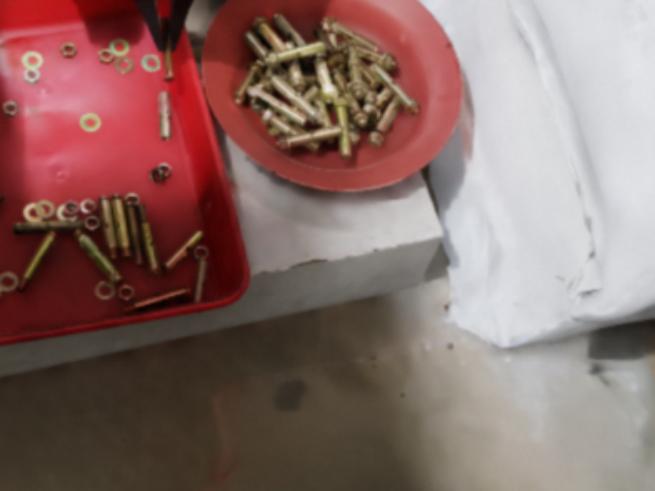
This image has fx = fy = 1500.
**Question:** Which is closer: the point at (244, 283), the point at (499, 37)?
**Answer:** Comparing the point at (244, 283) and the point at (499, 37), the smaller distance from the camera belongs to the point at (244, 283).

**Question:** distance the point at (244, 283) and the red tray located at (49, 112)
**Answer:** A string stretched from the point at (244, 283) to the red tray located at (49, 112) would measure 0.23 metres.

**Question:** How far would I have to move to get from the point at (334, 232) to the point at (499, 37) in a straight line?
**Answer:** Going straight from the point at (334, 232) to the point at (499, 37) covers 0.25 metres.

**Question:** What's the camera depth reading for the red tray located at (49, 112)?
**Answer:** The red tray located at (49, 112) sits 1.24 metres from the camera.

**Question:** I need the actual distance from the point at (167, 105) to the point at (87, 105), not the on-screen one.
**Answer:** The 3D distance between the point at (167, 105) and the point at (87, 105) comes to 0.07 metres.

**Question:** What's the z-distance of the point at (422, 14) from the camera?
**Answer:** The image puts the point at (422, 14) at a depth of 1.30 metres.

